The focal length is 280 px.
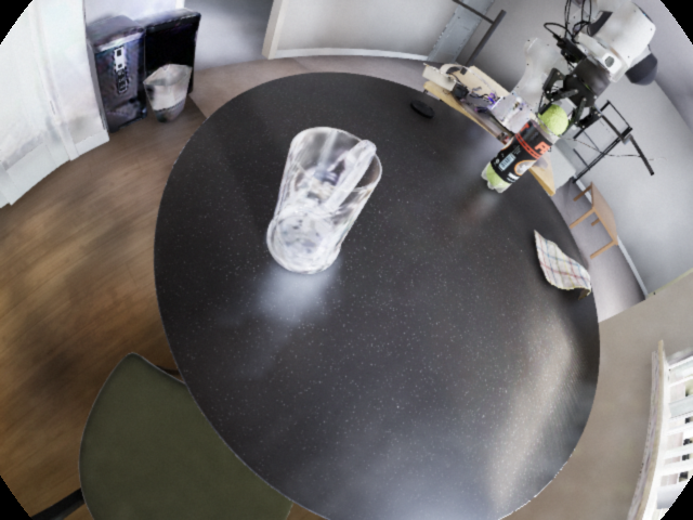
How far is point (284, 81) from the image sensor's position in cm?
53.8

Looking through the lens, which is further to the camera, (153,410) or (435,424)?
(153,410)

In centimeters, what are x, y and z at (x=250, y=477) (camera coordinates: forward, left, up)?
(39.8, 18.1, -41.0)

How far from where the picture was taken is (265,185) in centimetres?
38.2

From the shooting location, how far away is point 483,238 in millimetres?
495

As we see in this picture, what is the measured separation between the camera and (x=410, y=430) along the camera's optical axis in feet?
0.935

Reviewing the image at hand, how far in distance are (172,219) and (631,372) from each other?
51.21 inches

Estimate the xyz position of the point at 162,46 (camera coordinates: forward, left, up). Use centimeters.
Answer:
(103.5, 105.6, 123.0)

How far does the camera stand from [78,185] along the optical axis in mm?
954

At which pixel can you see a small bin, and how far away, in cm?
[167, 92], 111.8 cm

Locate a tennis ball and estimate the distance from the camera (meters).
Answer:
(551,115), 0.404 meters

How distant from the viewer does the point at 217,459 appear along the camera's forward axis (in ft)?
1.292

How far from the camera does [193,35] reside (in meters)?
1.131

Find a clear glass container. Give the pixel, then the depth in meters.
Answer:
(326,163), 0.293 meters

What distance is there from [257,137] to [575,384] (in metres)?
0.788

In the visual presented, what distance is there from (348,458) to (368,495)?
0.177 feet

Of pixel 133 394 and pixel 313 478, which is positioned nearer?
pixel 313 478

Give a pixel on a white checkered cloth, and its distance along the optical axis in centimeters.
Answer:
[560,272], 53.8 centimeters

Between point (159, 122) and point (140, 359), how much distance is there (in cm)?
153.2

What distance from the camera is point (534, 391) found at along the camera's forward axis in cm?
37.0

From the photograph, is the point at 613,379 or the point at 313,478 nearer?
the point at 313,478

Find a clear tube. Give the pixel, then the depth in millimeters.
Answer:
(524, 154), 488 millimeters
